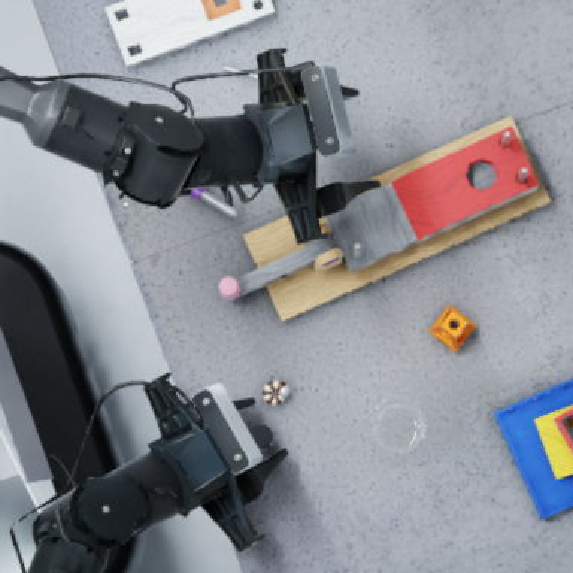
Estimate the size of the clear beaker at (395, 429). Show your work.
Physical size ≈ 4.9 cm
Edge pixels: (386, 450), (411, 399)
Size in the image = sqrt((411 - 386)^2 + (450 - 399)^2) = 57 px
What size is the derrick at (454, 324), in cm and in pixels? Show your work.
Physical size ≈ 3.0 cm
Edge pixels: (441, 341), (463, 314)
Size in the image = sqrt((463 - 441)^2 + (341 - 314)^2) = 35 px
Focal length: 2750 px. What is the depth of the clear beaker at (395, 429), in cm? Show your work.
Depth = focal length * physical size / size in the image = 2750 * 4.9 / 57 = 236.4 cm
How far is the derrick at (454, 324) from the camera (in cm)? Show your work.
Depth = focal length * physical size / size in the image = 2750 * 3.0 / 35 = 235.7 cm
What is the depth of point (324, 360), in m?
2.42
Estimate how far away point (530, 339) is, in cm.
242.1
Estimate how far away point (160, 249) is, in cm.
242.6
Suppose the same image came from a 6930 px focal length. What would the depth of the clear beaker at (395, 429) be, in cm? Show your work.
Depth = focal length * physical size / size in the image = 6930 * 4.9 / 57 = 595.7 cm
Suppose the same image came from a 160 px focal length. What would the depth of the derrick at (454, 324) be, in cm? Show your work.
Depth = focal length * physical size / size in the image = 160 * 3.0 / 35 = 13.7 cm
